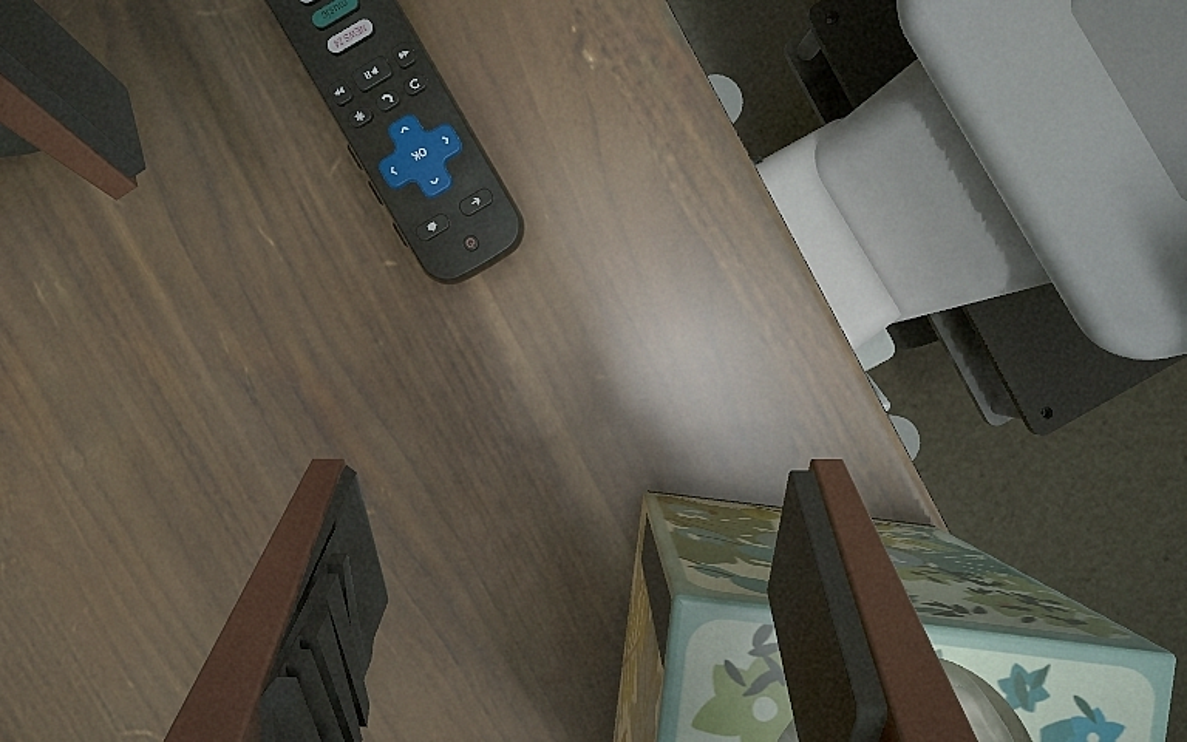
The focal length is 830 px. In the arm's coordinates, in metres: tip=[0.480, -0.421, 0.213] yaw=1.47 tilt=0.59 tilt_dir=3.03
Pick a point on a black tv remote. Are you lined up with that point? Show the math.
Black tv remote: pixel (354, 68)
Spot straight below the gripper: (585, 413)
Gap right in the picture ≈ -0.080 m
Gap up in the picture ≈ 0.122 m
Picture right, in the arm's axes = (cos(yaw), sin(yaw)) = (cos(1.47), sin(1.47)) = (0.101, 0.995)
Picture up, in the arm's axes = (-sin(yaw), cos(yaw)) = (-0.995, 0.101)
Move = gap right × picture right + gap up × picture up = -0.080 × (0.101, 0.995) + 0.122 × (-0.995, 0.101) = (-0.129, -0.067) m
Goal = tip + move = (0.480, -0.421) + (-0.129, -0.067) = (0.351, -0.488) m
Length of the move = √((-0.129)² + (-0.067)²) = 0.145 m
Lined up (within 0.02 m)? 0.145 ≥ 0.02, so no
